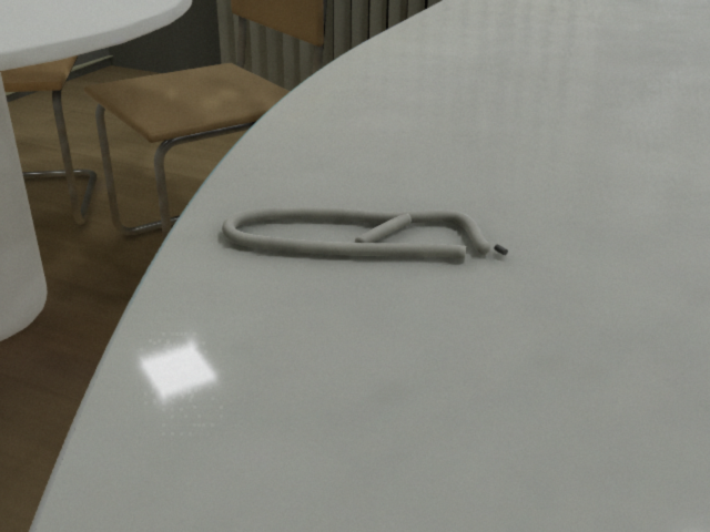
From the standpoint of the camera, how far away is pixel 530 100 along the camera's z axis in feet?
1.437

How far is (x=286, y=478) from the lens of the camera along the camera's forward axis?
183 mm

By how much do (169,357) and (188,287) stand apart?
0.039 m

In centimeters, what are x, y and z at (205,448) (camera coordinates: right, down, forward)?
(-3.7, 4.5, 19.1)

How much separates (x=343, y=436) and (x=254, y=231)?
0.118 metres

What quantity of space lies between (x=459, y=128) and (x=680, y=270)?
0.515 feet

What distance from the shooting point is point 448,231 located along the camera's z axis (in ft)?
0.969

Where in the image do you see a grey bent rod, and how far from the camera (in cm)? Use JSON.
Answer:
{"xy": [396, 218], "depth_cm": 29.3}

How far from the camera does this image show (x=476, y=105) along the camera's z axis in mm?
428

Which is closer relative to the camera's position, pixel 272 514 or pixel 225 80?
pixel 272 514

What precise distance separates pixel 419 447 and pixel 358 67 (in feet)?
1.141

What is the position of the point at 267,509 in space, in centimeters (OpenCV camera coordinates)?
(-2.0, 5.5, 17.4)

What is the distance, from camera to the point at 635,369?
22.1 centimetres

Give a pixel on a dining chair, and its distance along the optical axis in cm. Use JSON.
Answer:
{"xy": [153, 104], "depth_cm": 192.2}

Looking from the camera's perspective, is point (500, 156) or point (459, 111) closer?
point (500, 156)

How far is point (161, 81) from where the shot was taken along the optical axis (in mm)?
2096

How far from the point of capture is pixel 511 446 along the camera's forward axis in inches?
7.60

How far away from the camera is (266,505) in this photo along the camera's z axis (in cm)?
17.5

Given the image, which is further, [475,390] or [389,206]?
[389,206]
